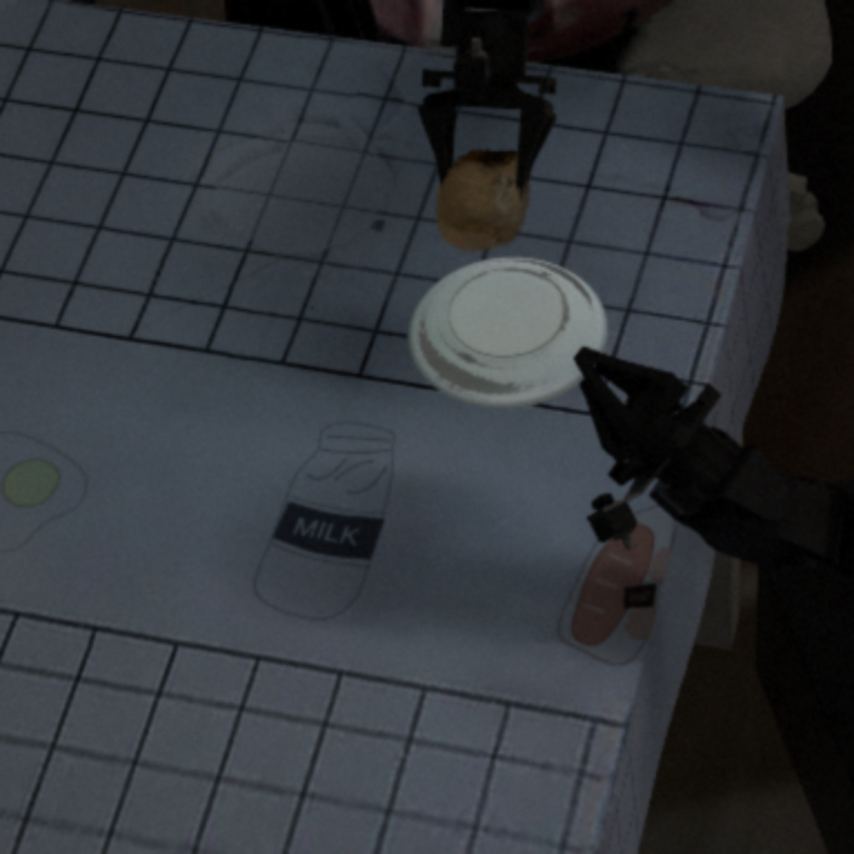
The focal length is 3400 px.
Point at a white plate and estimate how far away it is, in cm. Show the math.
Pixel: (541, 314)
Edges: (406, 333), (606, 333)
Apparent span = 606 - 406 = 200 px
True span: about 15.7 cm
Depth = focal length * true span / apparent span = 3400 * 15.7 / 200 = 266.9 cm
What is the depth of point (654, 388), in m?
2.646
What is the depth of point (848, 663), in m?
3.350
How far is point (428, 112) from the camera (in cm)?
274.5
